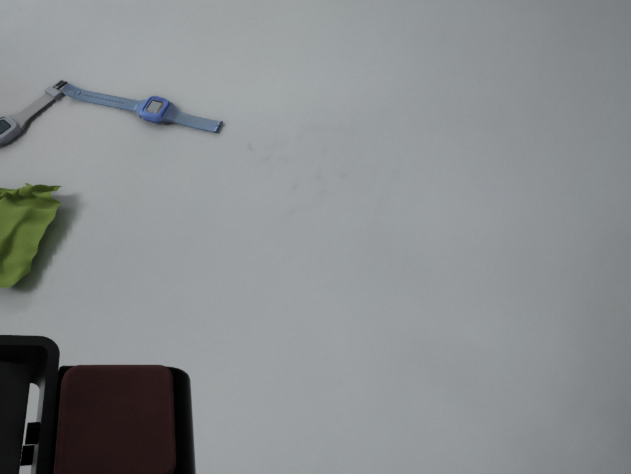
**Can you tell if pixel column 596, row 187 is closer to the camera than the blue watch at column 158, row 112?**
yep

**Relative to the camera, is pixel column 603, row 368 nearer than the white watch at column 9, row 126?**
yep

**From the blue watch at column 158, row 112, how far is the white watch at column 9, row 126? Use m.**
0.183 metres

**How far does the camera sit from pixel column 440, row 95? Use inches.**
23.5 inches

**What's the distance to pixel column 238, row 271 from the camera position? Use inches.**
19.9 inches

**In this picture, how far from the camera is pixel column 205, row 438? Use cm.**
42.9 centimetres

